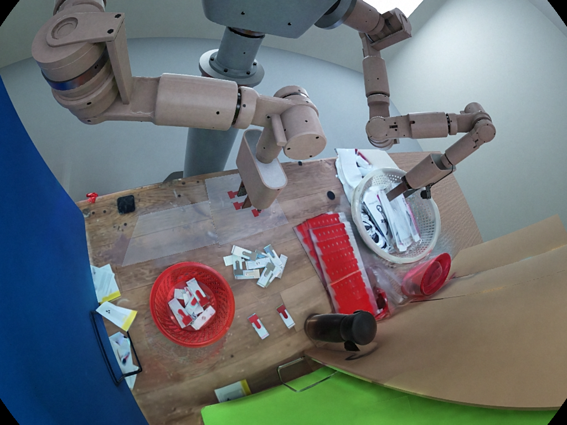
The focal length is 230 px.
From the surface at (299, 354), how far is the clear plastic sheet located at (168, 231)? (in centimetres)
About 44.7 centimeters.
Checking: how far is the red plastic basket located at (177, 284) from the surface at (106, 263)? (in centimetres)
About 18.1 centimeters.
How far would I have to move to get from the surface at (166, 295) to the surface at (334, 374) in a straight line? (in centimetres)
About 42.0 centimeters.
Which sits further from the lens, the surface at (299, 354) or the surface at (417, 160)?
The surface at (417, 160).
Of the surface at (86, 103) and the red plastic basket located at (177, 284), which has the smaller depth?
The surface at (86, 103).
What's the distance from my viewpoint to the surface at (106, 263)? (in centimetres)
About 41.6 centimeters.
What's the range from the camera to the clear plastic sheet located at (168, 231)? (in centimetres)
About 51.0 centimeters.
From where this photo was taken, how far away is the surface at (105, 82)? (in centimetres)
About 15.2 centimeters.
